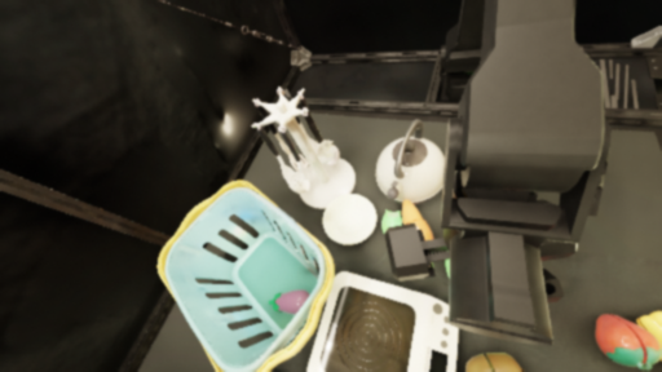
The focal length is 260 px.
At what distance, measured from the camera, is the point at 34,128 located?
0.310 m

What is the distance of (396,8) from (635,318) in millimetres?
676

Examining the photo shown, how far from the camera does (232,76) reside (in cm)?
56.1

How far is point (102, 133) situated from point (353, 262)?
0.428 meters

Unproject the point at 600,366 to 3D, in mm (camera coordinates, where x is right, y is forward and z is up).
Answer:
(316, 302, -212)

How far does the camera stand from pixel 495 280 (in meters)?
0.152

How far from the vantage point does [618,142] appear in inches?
16.44

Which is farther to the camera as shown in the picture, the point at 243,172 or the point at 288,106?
the point at 243,172

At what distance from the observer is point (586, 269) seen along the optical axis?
1.148 feet

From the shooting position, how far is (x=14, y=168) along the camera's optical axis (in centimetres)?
30.1

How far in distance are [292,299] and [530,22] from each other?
0.407 meters

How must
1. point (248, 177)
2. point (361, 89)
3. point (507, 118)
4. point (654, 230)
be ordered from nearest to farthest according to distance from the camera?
1. point (507, 118)
2. point (654, 230)
3. point (248, 177)
4. point (361, 89)

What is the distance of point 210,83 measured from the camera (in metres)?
0.515

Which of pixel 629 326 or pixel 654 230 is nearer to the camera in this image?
pixel 629 326

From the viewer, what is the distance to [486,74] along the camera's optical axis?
0.480ft

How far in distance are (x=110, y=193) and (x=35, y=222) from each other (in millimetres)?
85

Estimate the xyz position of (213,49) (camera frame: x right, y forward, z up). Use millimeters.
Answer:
(-232, 511, 270)

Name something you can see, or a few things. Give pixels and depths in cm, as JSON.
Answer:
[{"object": "white utensil stand", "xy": [320, 191], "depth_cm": 52.0}, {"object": "toy plate", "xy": [348, 225], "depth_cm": 47.1}, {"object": "teal basket", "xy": [177, 260], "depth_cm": 40.6}, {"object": "white spatula", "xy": [294, 184], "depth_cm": 49.3}]
